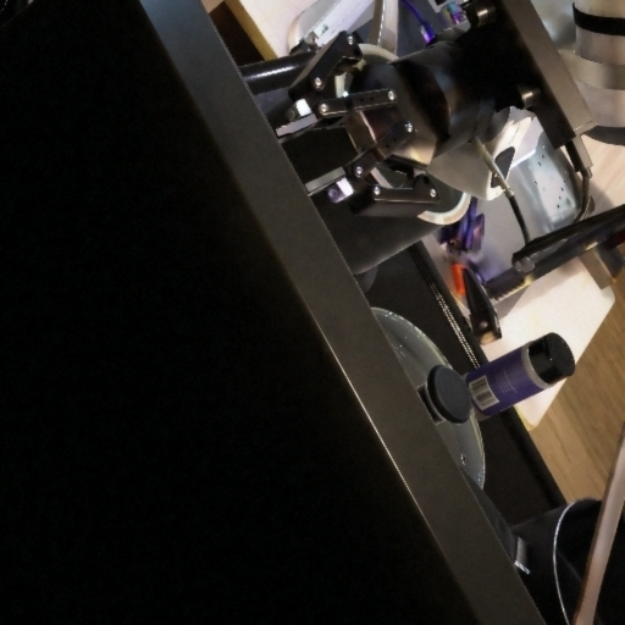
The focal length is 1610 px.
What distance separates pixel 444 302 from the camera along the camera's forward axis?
1577mm

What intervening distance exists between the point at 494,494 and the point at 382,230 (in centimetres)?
29.5

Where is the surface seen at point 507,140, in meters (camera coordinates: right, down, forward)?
(0.142, -0.125, 1.176)

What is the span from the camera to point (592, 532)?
58.04 inches

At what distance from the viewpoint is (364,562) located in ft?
3.024

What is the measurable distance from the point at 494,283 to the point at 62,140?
102.3 cm

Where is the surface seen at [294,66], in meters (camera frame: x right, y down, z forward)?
(-0.017, -0.238, 1.555)

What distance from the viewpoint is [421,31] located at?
6.314ft

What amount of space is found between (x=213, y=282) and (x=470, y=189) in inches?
13.36

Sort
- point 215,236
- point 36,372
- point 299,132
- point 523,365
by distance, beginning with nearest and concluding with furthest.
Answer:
point 215,236 → point 36,372 → point 299,132 → point 523,365

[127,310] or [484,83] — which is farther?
[484,83]

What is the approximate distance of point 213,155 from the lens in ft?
2.968

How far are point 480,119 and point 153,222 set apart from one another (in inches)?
12.04

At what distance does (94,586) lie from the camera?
1.032 m

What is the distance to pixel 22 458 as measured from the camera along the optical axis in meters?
1.036

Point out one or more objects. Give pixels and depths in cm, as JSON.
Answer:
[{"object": "small spice jar", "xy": [487, 397], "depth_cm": 150.6}, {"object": "wooden spoons", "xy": [606, 535], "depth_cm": 142.1}]

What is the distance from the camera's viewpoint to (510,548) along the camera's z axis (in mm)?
1322

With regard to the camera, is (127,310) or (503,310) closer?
(127,310)
